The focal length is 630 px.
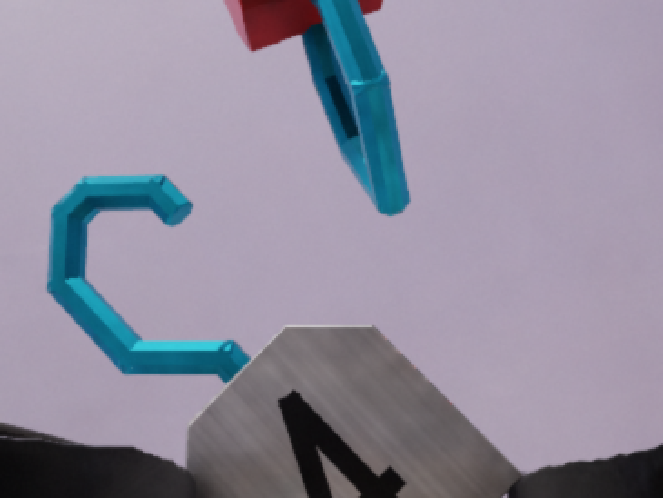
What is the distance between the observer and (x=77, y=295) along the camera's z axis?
0.09m

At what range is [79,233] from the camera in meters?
0.09

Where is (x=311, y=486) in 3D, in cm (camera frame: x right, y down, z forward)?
(-0.3, 3.0, 7.7)

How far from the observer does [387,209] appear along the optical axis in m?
0.08

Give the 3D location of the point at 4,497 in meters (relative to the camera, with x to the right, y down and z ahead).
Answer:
(-0.019, 0.014, 0.036)

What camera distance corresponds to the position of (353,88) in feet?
0.25

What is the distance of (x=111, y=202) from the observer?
0.287 ft

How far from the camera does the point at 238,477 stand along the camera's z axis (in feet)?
0.26

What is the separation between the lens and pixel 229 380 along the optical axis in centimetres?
8.2

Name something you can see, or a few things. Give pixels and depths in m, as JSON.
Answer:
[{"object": "tag", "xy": [349, 458], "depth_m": 0.078}]

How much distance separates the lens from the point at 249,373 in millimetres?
81

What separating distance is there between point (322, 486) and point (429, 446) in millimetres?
14
